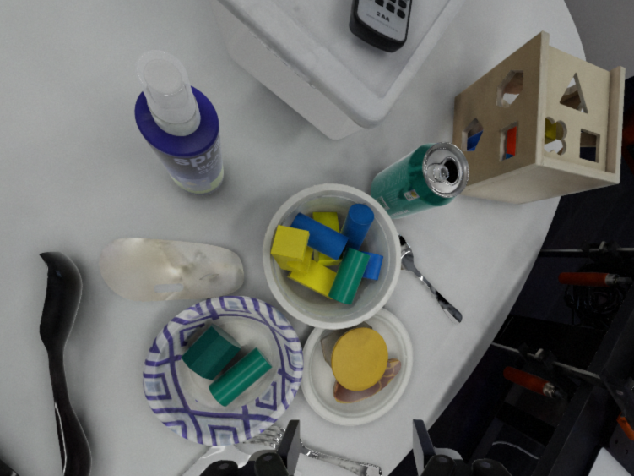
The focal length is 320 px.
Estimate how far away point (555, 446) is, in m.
0.353
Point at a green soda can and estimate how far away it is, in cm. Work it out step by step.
Location: (437, 173)
Edges: (405, 156), (437, 206)
Apparent size = √((437 − 405)² + (206 − 156)²) = 59 px
Physical size ≈ 6.3 cm
Depth = focal length × physical size / apparent size = 320 × 6.3 / 59 = 34.2 cm
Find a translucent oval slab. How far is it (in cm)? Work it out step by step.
Location: (139, 270)
Edges: (169, 299), (173, 241)
Apparent size = √((173 − 169)² + (299 − 241)²) = 58 px
Physical size ≈ 6.2 cm
Depth = focal length × physical size / apparent size = 320 × 6.2 / 58 = 34.2 cm
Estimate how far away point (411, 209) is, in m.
0.355
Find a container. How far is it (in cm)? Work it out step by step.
Location: (175, 89)
Edges: (145, 96), (188, 76)
Apparent size = √((188 − 145)² + (96 − 76)²) = 47 px
Physical size ≈ 2.6 cm
Depth = focal length × physical size / apparent size = 320 × 2.6 / 47 = 17.7 cm
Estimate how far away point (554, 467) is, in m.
0.343
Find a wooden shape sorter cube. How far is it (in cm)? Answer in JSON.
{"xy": [550, 67], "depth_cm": 35.0}
